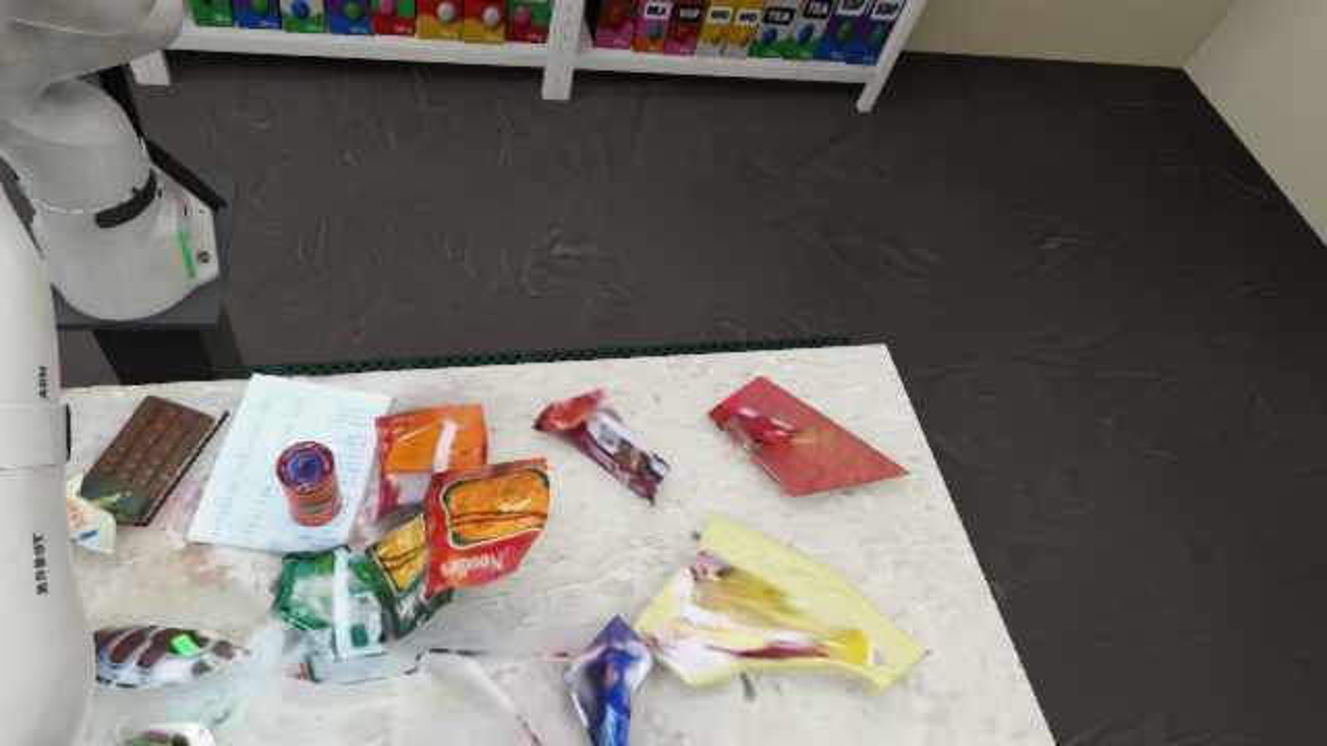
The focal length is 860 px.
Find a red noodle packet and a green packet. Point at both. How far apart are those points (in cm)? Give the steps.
Red noodle packet: at (494, 535), depth ≈ 80.0 cm
Green packet: at (341, 622), depth ≈ 81.7 cm
Offset in the image plane ≈ 17.3 cm
Depth offset = 81.7 - 80.0 = 1.7 cm
Distance = √(offset in the image plane² + depth offset²) = √(17.3² + 1.7²) = 17.4 cm
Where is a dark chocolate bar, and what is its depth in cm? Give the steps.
Position in the image: (137, 458)
Edge pixels: (120, 429), (184, 475)
Apparent size = √((184 - 120)² + (475 - 429)²) = 79 px
True size ≈ 8.6 cm
Distance from the camera = focal length · true size / apparent size = 860 · 8.6 / 79 = 93.6 cm
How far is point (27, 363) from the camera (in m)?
0.366
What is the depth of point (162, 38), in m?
0.771
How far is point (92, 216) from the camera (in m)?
0.848
